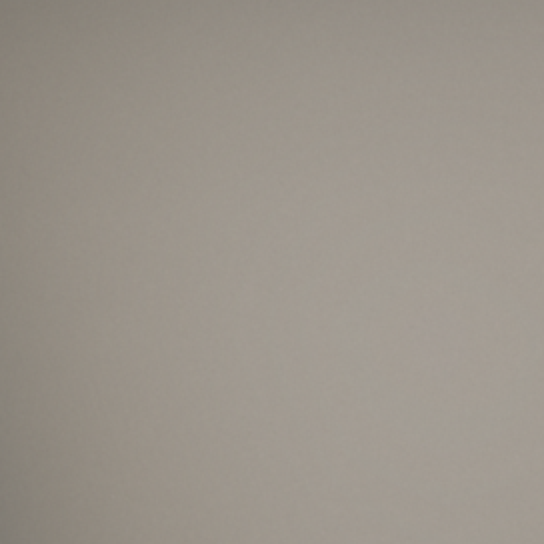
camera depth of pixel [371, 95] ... 8.1 in.
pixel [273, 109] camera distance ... 8.2 in.
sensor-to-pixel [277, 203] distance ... 8.4 in.
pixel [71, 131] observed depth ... 8.3 in.
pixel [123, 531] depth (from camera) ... 9.1 in.
